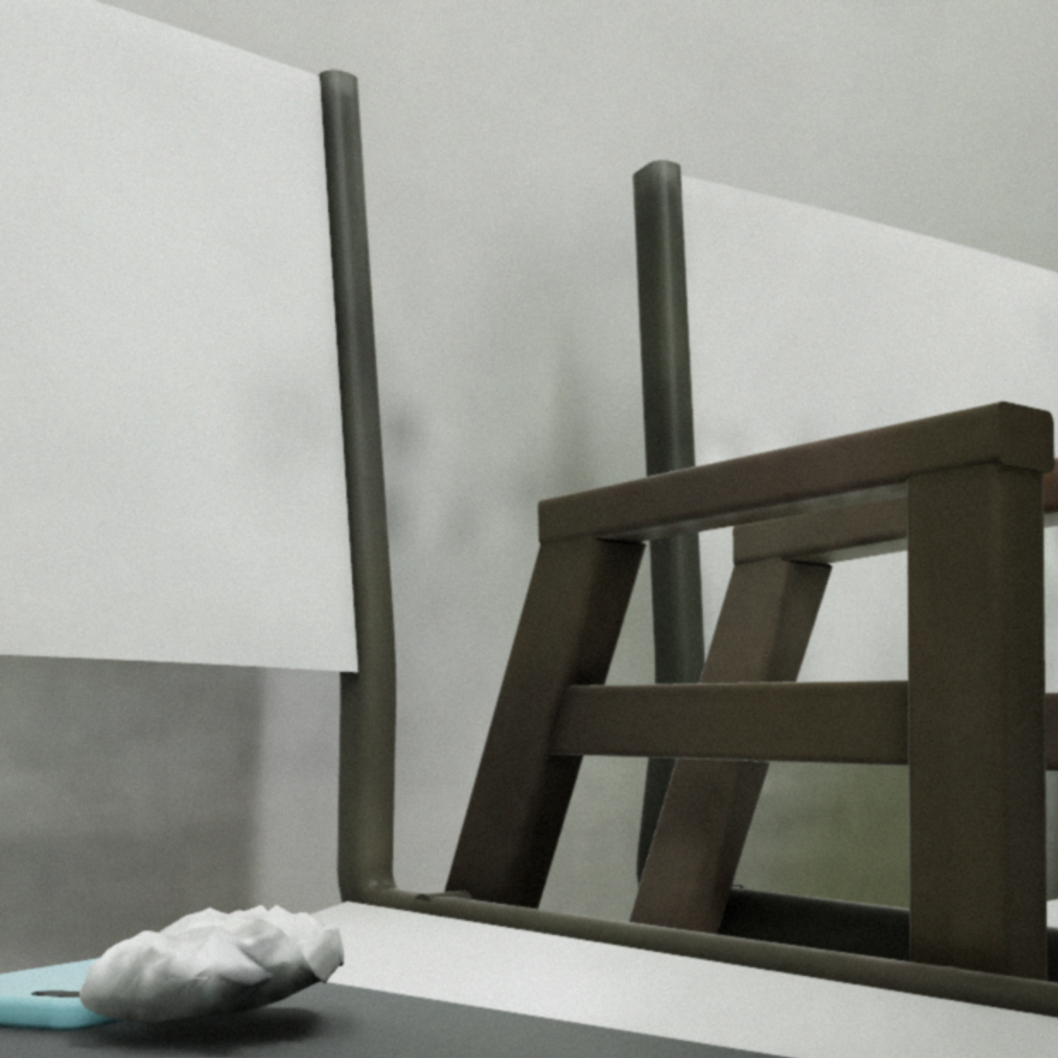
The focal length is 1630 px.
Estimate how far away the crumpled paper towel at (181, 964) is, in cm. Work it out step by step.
Real span ≈ 7.4 cm
Edges: (86, 975), (343, 948)
Apparent span = √((343 − 86)² + (975 − 948)²) = 258 px
Depth = focal length × real span / apparent span = 1630 × 7.4 / 258 = 46.8 cm
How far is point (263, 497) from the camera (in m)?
0.78
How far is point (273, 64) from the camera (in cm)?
80.6
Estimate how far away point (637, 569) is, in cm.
73.7
